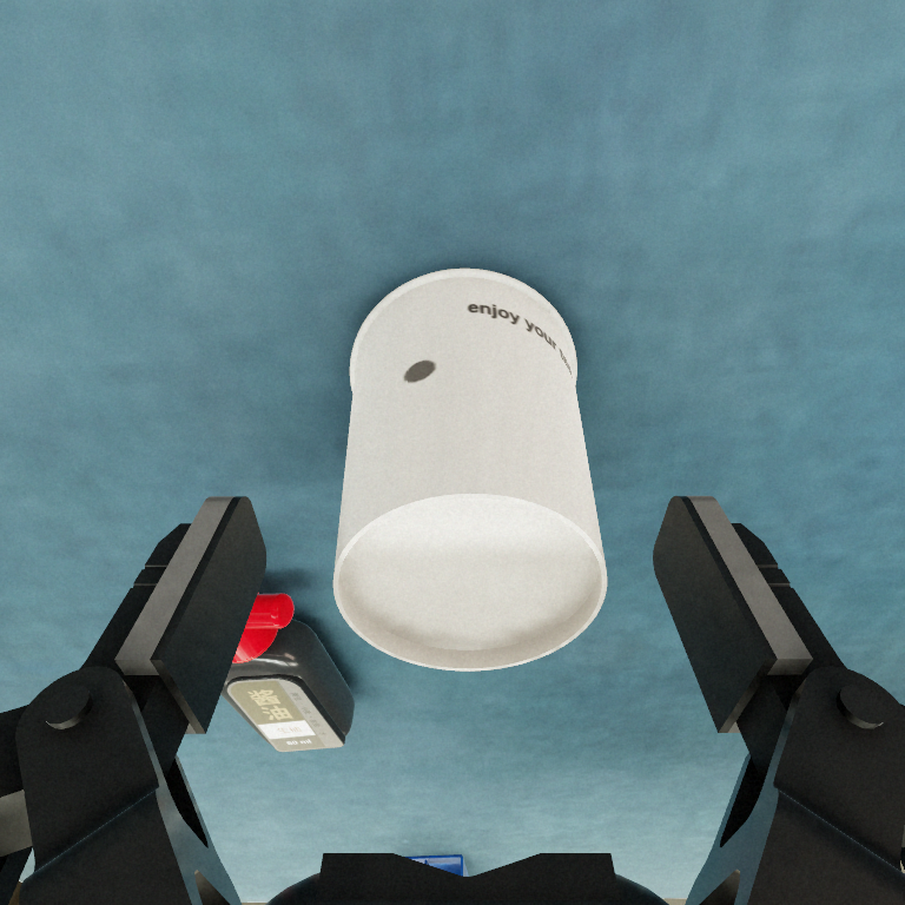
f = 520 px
fingertip-to-white paper cup at pixel [454, 400] distance: 1.0 inches
fingertip-to-black bottle at pixel [292, 702] distance: 7.0 inches
fingertip-to-spot at pixel [618, 374] distance: 3.4 inches
fingertip-to-spot at pixel [157, 265] distance: 4.6 inches
fingertip-to-spot at pixel [232, 760] distance: 13.0 inches
